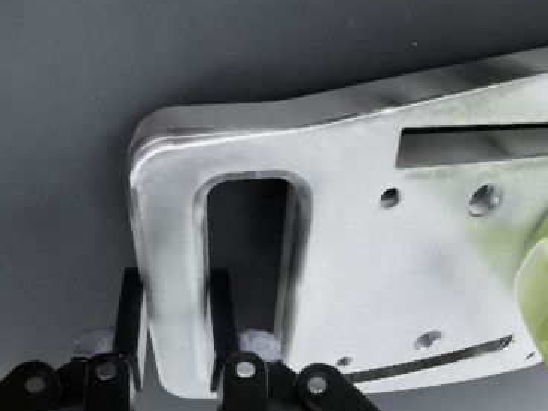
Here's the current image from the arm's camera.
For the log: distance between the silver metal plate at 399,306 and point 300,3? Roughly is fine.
approx 11 cm
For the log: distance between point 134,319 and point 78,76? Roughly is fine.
approx 8 cm
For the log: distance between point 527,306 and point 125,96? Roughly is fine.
approx 14 cm
